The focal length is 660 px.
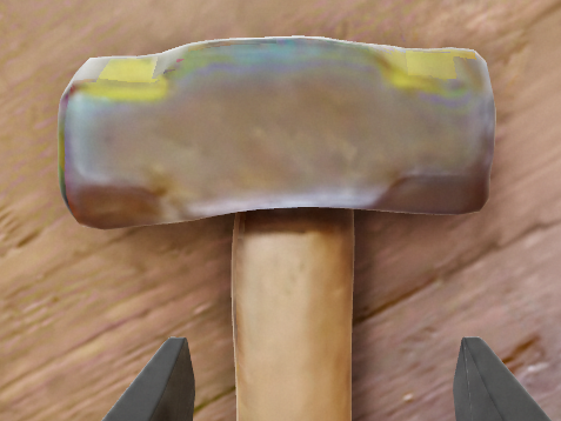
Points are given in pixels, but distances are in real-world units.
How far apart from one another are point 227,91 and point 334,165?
2.8 cm

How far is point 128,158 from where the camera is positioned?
14.7 centimetres

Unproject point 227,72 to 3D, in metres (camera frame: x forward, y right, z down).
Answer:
(0.145, -0.011, -0.030)

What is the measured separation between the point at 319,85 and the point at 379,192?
0.03 metres

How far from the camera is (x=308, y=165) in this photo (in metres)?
0.14

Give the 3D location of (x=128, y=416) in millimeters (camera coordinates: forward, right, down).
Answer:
(89, -20, 27)

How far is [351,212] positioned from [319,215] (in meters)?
0.01

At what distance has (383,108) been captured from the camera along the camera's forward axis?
0.469ft

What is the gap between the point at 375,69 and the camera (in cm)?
14.3

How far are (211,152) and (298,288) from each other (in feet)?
0.12

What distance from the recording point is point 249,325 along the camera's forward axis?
0.15m

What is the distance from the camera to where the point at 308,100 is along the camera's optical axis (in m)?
0.14

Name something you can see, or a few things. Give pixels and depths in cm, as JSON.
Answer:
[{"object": "hammer", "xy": [137, 165], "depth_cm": 14.7}]

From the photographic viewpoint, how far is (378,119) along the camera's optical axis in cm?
14.3

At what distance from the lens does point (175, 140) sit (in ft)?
0.48
